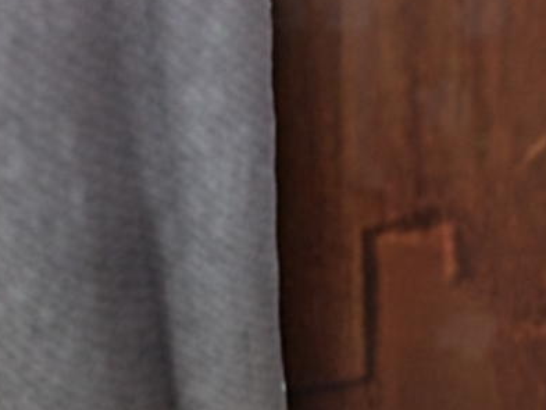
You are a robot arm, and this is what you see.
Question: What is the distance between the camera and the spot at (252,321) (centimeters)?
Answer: 8.7 centimeters

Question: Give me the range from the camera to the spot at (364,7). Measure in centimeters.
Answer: 9.5 centimeters

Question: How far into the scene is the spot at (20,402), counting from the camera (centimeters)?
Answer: 7.4 centimeters

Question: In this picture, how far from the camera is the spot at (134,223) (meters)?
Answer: 0.077 meters

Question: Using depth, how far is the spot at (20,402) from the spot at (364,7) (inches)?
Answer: 2.2 inches

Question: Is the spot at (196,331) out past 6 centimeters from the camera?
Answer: yes

